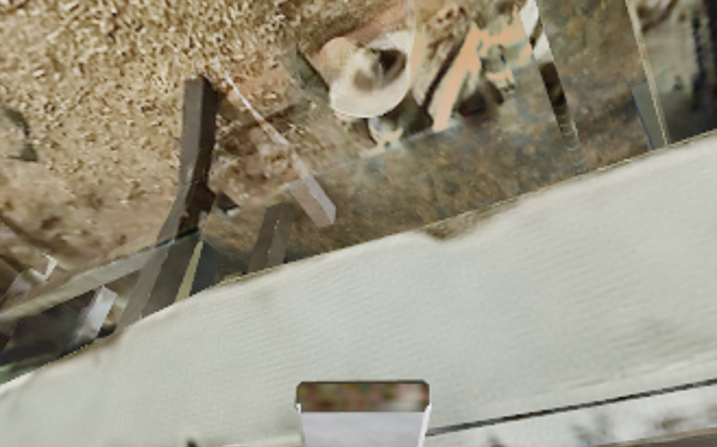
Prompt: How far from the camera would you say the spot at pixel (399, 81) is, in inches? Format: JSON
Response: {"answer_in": 35.1}

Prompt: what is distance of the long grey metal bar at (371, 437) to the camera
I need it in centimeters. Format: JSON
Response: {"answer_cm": 9.6}

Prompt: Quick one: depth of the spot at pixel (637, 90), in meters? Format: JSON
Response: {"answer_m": 1.183}

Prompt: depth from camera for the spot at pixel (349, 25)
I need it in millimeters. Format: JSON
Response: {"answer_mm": 847}

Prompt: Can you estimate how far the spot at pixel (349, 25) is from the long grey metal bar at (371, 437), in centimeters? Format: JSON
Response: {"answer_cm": 81.8}

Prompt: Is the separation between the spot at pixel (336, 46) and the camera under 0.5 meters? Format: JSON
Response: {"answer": false}

